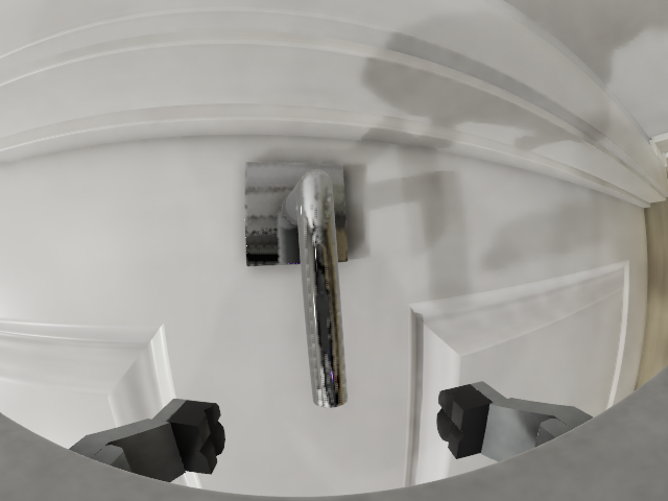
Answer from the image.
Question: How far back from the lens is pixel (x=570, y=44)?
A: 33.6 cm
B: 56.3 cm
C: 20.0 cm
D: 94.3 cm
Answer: C

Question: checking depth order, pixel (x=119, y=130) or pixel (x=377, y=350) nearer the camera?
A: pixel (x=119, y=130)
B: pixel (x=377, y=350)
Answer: A

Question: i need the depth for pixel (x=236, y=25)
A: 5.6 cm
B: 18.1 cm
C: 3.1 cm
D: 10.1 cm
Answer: D

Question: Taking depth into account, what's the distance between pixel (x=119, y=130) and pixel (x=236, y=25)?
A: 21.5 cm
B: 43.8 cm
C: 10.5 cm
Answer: C

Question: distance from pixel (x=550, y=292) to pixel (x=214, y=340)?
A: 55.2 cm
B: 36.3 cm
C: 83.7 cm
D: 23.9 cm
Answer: B

